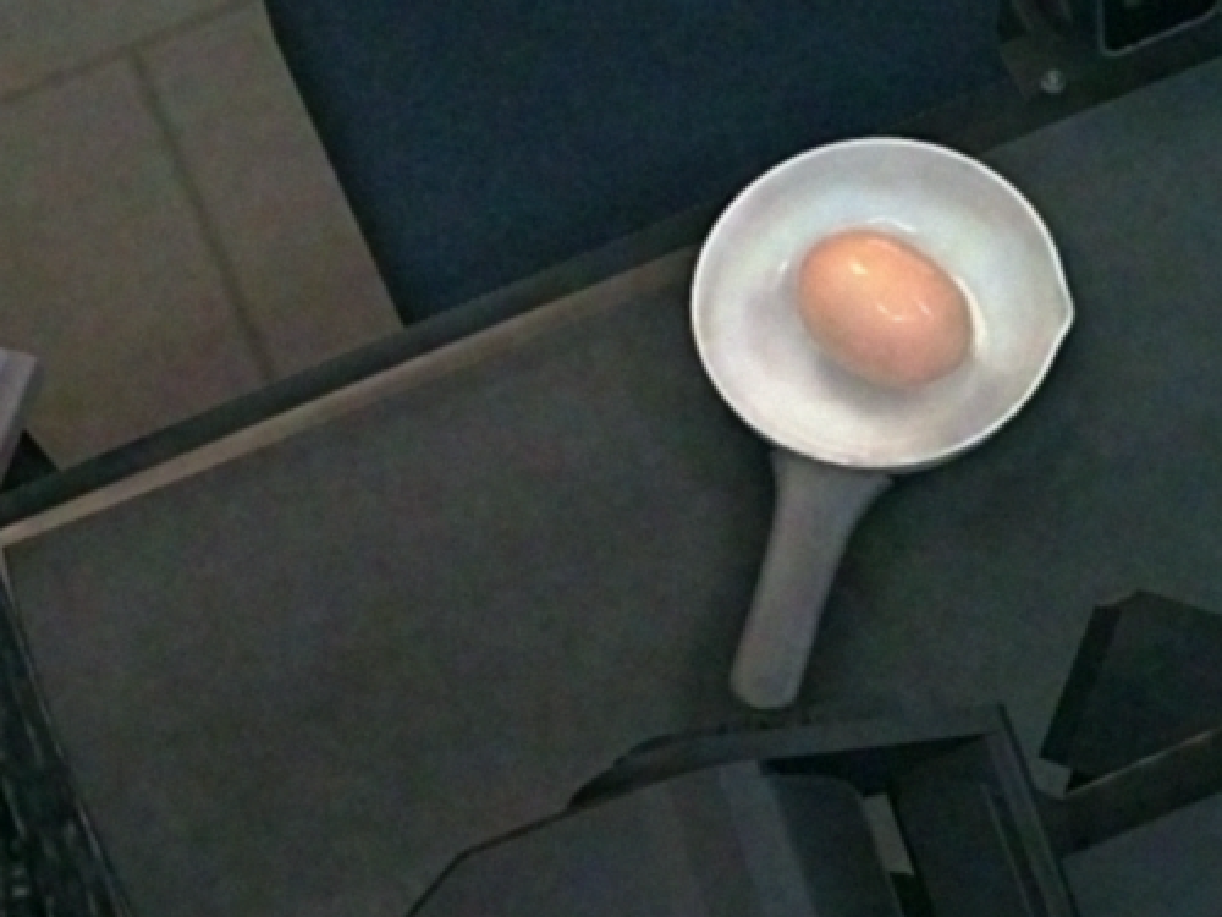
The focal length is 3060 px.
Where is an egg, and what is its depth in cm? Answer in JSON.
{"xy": [881, 309], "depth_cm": 95.0}
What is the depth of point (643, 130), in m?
1.35
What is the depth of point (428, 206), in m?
1.36
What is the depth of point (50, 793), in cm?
96.4
